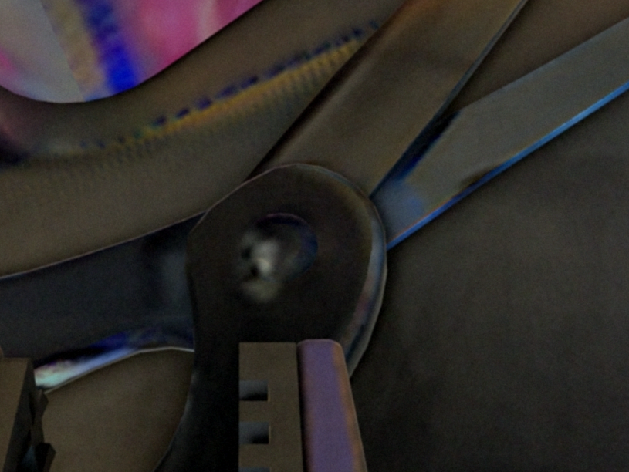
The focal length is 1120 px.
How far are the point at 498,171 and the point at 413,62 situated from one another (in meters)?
0.020

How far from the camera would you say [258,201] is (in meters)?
0.147

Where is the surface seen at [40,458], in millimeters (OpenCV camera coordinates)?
(-20, 16, 80)

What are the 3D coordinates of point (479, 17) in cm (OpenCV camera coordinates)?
(2.3, -3.1, 16.2)

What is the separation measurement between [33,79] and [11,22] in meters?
0.013

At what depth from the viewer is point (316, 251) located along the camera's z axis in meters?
0.142

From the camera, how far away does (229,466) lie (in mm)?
130

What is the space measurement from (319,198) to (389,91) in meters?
0.021

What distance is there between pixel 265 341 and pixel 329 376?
0.200 feet

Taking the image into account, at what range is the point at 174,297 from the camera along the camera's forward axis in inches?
5.59

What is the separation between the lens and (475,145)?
15.4cm

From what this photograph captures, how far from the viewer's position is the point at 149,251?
0.477ft

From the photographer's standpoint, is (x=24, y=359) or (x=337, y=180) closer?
(x=24, y=359)

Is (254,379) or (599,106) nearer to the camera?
(254,379)

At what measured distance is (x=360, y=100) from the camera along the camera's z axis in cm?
15.6

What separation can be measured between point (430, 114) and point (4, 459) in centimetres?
9.7

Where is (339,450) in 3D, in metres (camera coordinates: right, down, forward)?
(0.002, 0.014, 0.071)

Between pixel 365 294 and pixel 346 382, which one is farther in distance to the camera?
pixel 365 294

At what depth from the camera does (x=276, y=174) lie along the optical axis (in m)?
0.148

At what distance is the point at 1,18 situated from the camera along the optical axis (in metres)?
0.152
